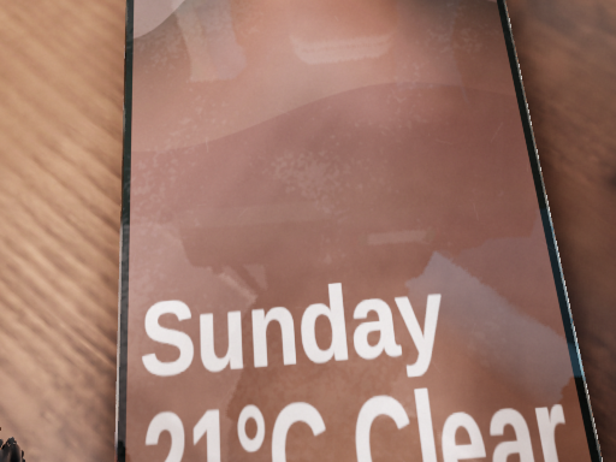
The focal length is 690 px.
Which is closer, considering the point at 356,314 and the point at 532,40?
the point at 356,314

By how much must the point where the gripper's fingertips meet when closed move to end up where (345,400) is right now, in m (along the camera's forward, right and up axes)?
(0.020, 0.003, -0.006)

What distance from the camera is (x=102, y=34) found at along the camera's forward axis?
0.500 feet

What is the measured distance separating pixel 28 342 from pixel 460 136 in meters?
0.09

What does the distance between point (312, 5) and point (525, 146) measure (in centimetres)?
5.1

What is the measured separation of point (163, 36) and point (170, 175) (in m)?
0.03

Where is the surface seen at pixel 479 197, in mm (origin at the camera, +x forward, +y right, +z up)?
(124, 31, 6)

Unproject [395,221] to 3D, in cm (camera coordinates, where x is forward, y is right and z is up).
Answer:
(12.3, 1.6, 0.2)

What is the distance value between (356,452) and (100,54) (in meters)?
0.10

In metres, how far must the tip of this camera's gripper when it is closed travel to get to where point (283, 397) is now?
0.02

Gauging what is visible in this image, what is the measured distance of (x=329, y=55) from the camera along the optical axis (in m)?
0.14

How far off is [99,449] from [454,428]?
0.200 feet

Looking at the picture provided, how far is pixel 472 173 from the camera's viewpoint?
0.412 feet

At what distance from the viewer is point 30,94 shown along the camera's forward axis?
0.15 meters

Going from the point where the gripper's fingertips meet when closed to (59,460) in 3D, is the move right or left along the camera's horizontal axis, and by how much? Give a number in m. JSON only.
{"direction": "left", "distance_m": 0.046}

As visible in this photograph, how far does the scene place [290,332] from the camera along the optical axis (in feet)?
0.39

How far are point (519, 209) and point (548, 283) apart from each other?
14 millimetres

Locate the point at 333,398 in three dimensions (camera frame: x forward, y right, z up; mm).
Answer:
(113, 4, -27)

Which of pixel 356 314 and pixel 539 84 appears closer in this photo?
pixel 356 314

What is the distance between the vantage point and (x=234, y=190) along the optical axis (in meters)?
0.13

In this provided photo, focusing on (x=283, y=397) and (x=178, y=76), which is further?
(x=178, y=76)

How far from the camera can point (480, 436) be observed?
0.11m

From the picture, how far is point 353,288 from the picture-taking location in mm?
120

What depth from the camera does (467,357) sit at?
0.375 ft
